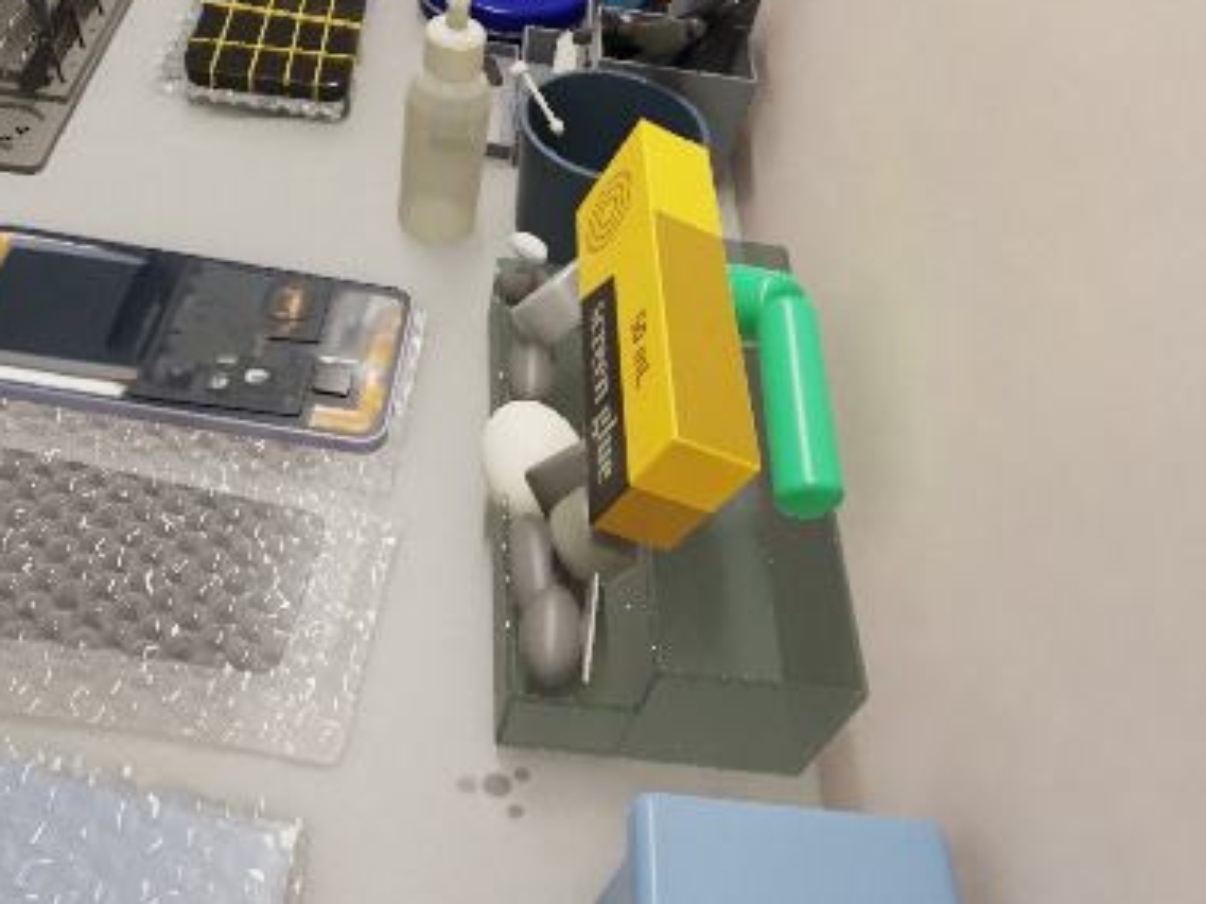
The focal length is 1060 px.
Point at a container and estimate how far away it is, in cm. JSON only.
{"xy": [653, 520], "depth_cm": 28.1}
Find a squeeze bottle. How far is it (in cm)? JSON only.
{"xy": [440, 173], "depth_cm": 41.2}
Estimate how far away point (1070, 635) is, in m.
0.21
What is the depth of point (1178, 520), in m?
0.18
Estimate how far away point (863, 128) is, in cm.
35.6
